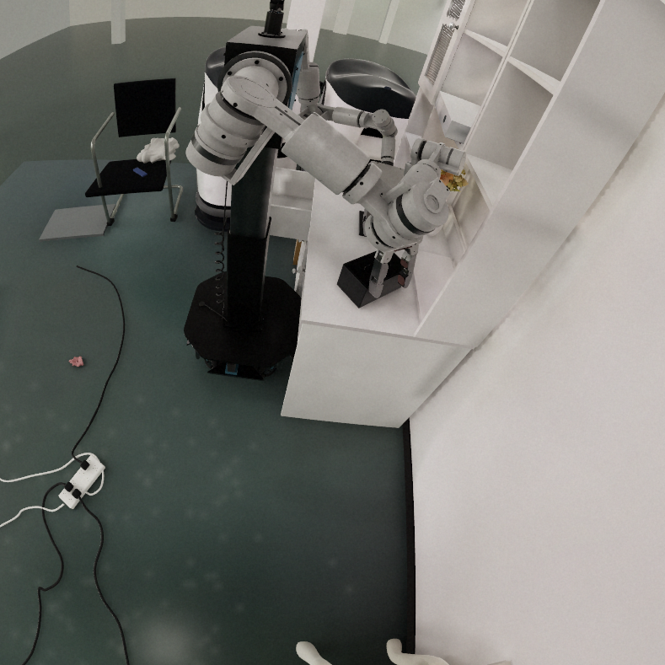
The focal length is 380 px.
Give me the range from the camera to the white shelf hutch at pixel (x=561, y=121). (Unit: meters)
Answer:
0.60 metres
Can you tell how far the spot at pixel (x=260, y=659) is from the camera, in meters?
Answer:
1.09 metres
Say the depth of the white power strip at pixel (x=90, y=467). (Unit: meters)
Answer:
1.36 metres
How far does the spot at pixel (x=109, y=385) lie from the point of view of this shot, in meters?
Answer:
1.63 metres
